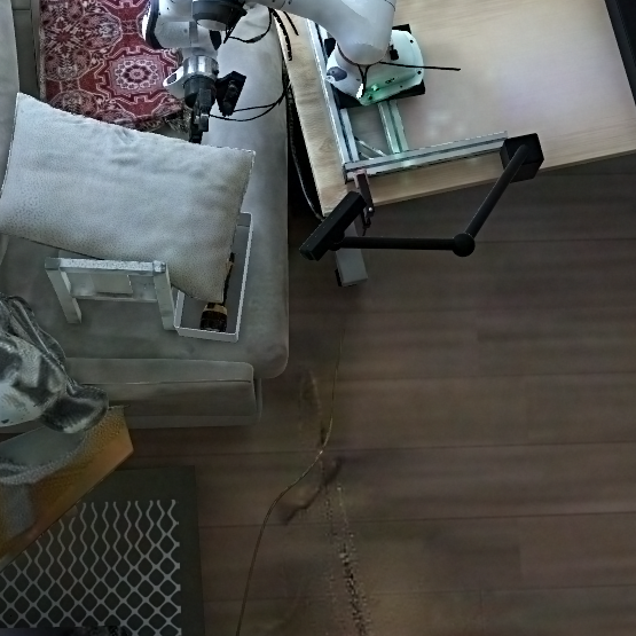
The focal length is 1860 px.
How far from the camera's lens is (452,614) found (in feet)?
15.87

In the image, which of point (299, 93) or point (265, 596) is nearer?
point (299, 93)

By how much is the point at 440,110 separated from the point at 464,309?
32.23 inches

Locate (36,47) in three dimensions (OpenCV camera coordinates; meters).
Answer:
(-0.713, -0.684, 4.707)

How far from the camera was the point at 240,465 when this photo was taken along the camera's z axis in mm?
4902

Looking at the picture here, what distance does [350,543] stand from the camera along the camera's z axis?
15.968 feet

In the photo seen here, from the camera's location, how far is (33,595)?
4.78 m

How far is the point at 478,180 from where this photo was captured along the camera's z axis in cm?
434.9

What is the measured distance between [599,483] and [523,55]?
3.976ft

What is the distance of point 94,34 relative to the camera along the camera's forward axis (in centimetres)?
464.0

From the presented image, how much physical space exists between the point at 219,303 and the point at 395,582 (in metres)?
1.01

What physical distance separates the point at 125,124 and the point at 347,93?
0.62m

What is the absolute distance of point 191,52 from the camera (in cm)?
442.1

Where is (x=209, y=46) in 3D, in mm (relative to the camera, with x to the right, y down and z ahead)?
(-258, -643, 4404)

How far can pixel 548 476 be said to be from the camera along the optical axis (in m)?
4.95

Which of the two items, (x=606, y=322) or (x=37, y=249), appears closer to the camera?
(x=37, y=249)
